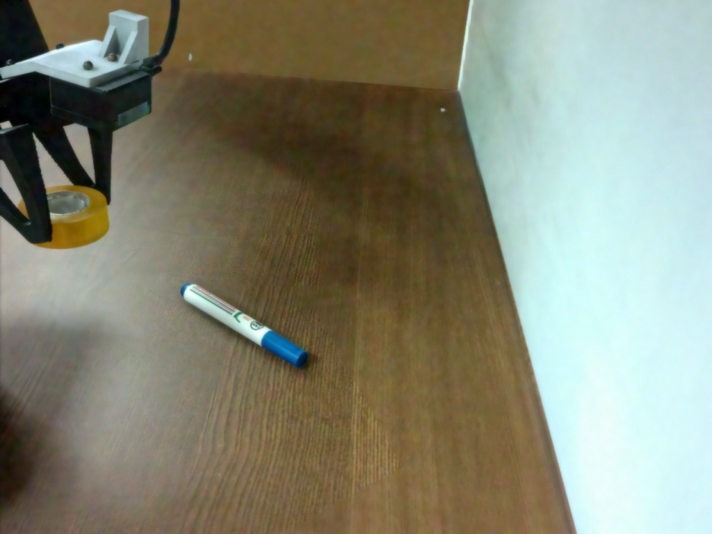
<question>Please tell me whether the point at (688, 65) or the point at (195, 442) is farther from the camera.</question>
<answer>the point at (195, 442)</answer>
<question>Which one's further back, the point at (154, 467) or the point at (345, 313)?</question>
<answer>the point at (345, 313)</answer>
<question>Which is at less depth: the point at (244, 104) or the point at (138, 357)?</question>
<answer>the point at (138, 357)</answer>
